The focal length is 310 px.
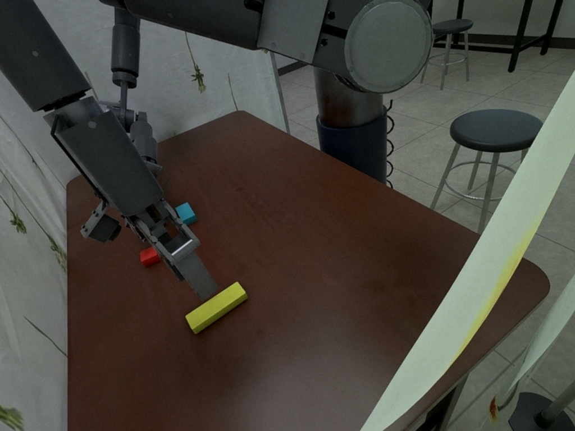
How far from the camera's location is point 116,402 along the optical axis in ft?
1.247

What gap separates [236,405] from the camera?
0.350 metres

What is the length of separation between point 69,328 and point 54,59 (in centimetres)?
42.7

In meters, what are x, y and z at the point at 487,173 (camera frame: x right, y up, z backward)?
(1.115, 0.233, -1.701)

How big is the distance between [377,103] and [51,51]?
2.059 ft

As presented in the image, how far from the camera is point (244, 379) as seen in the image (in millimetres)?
370

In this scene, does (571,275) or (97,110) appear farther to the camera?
(571,275)

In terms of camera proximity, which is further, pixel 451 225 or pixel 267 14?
pixel 451 225

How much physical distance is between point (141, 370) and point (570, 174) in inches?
81.00

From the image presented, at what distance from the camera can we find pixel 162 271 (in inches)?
21.31

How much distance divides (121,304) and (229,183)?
1.118 ft

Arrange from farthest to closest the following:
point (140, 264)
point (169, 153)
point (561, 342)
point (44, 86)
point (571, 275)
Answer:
point (571, 275) → point (561, 342) → point (169, 153) → point (140, 264) → point (44, 86)

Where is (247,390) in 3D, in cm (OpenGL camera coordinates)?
(-4.7, -20.6, -36.0)

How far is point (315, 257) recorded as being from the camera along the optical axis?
495mm

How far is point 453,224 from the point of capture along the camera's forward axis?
49.0cm

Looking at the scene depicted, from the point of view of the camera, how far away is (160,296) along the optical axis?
1.634 ft

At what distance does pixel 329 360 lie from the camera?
36.8 centimetres
